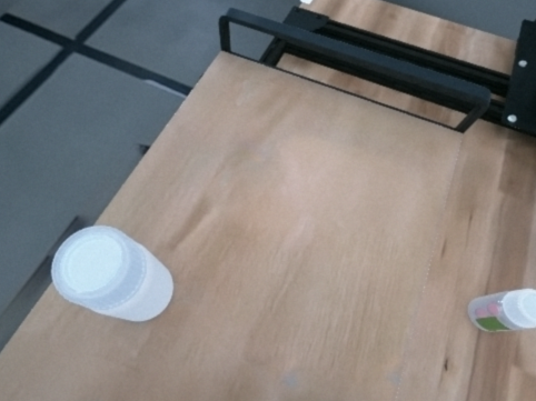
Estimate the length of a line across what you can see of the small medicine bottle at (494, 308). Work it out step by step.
True size ~ 3.3 cm
Opposite edges: (491, 294), (499, 330)
Apparent size = sqrt((499 - 491)**2 + (330 - 294)**2) = 37 px
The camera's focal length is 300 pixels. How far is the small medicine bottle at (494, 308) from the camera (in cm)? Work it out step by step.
Distance = focal length * true size / apparent size = 300 * 3.3 / 37 = 26.8 cm
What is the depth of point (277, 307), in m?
0.166
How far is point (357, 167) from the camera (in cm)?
20.1
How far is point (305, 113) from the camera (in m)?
0.218
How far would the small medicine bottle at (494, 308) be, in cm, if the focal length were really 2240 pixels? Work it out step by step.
Distance = focal length * true size / apparent size = 2240 * 3.3 / 37 = 199.8 cm
